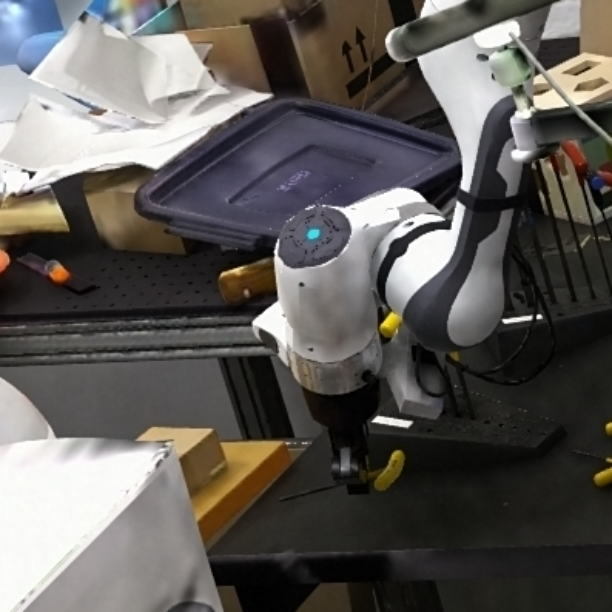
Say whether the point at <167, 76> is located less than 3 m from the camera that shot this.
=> no
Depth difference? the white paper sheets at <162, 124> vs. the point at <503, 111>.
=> roughly 1.07 m
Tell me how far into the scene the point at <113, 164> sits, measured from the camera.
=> roughly 4.68 m
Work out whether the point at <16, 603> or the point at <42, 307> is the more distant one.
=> the point at <42, 307>
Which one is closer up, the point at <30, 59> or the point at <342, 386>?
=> the point at <342, 386>
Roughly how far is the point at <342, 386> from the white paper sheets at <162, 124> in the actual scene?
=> roughly 0.97 m
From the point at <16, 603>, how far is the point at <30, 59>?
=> roughly 1.97 m
